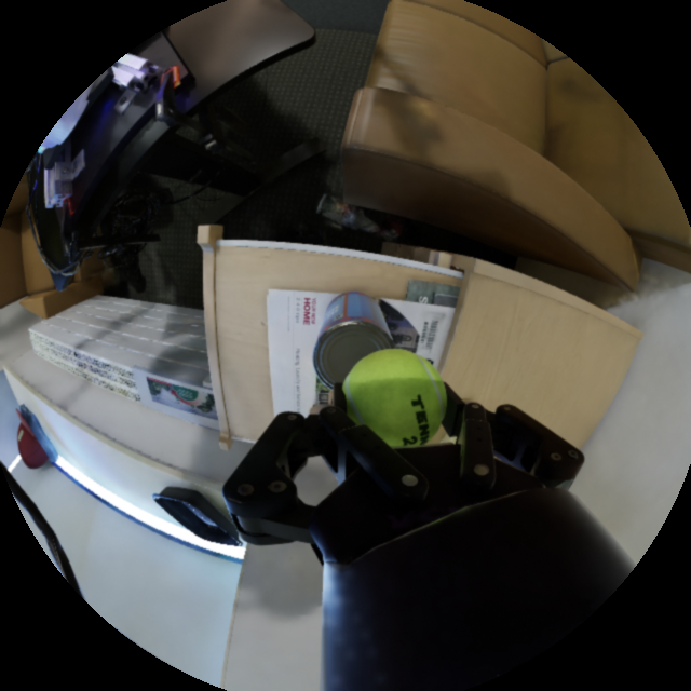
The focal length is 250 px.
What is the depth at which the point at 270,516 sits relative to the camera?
0.205 ft

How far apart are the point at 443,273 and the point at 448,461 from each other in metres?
0.268

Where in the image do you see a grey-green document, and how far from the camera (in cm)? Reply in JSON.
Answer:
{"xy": [432, 297], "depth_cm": 30.5}

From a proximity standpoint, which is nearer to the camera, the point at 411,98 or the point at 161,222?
the point at 411,98

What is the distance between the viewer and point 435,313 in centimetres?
31.1

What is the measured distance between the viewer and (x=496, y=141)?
21.2 cm

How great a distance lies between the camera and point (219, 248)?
0.281 metres

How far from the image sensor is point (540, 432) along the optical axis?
0.086 m

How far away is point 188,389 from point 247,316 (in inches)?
11.99

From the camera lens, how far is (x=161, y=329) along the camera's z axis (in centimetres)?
66.2

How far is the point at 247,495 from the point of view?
0.062 metres

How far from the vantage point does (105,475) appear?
17.13 inches

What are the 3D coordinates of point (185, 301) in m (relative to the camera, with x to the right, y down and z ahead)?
(-0.764, -0.208, 1.019)

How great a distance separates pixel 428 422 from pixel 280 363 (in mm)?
262

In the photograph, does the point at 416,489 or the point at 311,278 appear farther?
the point at 311,278

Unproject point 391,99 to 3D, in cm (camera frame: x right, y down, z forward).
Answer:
(5.6, -29.8, 19.8)

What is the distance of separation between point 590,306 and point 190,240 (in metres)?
1.313

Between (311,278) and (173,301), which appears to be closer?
(311,278)
